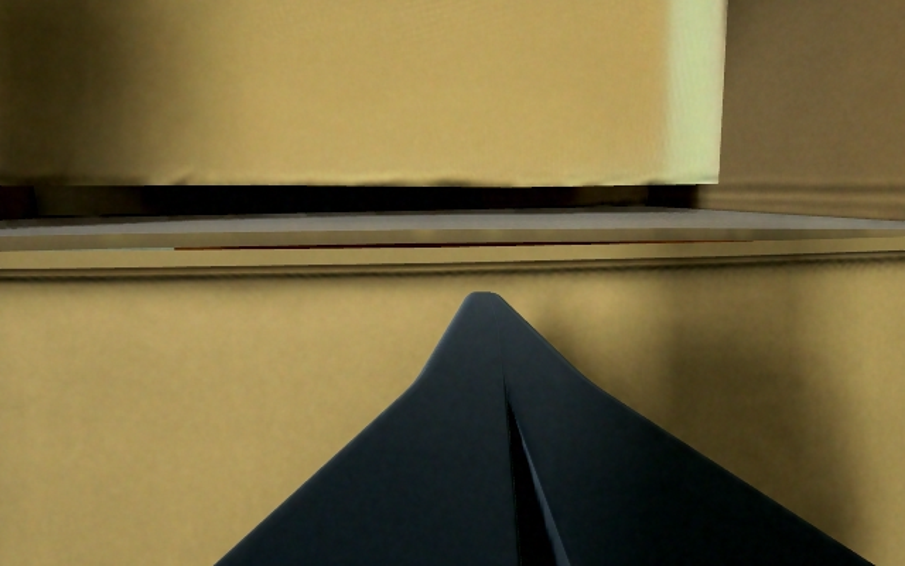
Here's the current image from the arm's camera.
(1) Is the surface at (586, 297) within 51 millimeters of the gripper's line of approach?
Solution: Yep.
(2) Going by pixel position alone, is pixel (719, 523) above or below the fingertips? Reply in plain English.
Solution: In the 2D image, pixel (719, 523) is below the fingertips.
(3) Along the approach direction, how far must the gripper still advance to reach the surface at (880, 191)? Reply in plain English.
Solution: Approximately 150 millimeters.
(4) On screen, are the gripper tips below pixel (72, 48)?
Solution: Yep.
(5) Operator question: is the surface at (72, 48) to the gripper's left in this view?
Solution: Yep.
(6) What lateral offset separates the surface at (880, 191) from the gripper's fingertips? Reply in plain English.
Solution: Should be 172 millimeters to the right.
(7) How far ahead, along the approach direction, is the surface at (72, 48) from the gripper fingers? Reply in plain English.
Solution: The surface at (72, 48) is 153 millimeters ahead.
